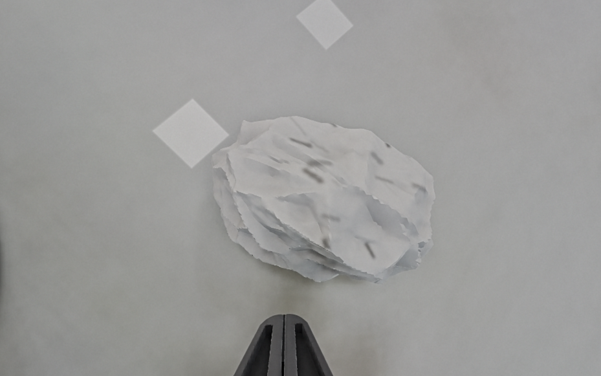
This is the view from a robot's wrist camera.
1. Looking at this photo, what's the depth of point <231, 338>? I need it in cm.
roughly 15.5 cm
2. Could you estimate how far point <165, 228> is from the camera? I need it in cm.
roughly 15.0 cm
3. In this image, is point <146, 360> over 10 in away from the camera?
no
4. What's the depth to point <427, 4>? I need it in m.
roughly 0.206 m
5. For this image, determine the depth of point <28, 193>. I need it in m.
roughly 0.137 m
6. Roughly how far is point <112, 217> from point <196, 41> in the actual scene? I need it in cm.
roughly 12.2 cm
